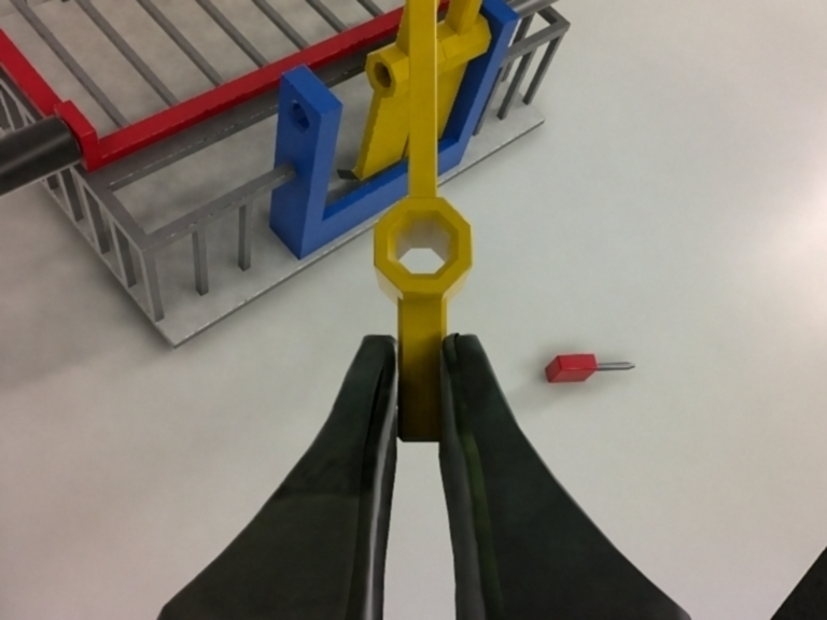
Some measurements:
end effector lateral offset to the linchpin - right 0.064 m
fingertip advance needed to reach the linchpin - 0.134 m
